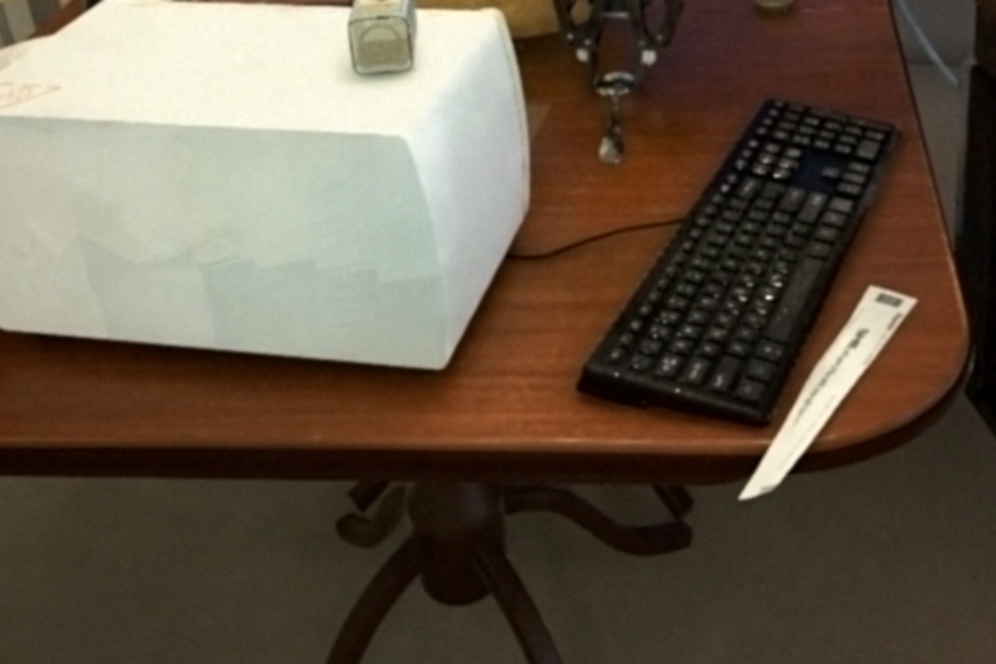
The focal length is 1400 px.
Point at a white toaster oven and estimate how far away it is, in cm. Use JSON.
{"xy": [132, 177], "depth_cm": 96.1}
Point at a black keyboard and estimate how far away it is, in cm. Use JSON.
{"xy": [821, 182], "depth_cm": 119.5}
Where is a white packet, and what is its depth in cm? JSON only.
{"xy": [817, 400], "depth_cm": 94.4}
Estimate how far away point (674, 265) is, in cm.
107.0
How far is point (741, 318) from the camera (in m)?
1.018
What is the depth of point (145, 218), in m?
0.975
